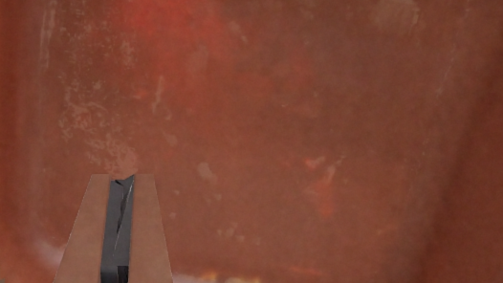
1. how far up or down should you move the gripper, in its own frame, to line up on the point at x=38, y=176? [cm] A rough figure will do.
9 down
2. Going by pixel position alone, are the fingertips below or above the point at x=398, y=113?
below
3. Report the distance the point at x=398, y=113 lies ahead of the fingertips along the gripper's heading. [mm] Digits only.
179
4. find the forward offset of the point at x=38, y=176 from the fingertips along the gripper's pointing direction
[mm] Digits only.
206
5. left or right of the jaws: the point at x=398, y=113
right
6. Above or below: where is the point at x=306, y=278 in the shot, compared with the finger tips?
below
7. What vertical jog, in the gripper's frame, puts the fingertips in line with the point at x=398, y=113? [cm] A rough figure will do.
4 down
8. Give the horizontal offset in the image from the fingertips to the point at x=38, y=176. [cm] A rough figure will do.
6 to the left
